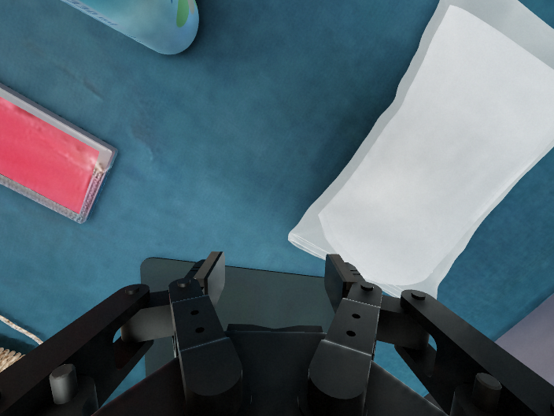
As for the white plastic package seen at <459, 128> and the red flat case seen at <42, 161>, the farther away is the red flat case.
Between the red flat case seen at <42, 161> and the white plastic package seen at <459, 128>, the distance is 0.373 m.
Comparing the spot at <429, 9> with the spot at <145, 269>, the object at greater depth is the spot at <145, 269>.
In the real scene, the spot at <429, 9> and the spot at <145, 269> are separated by 0.379 m, point to point.
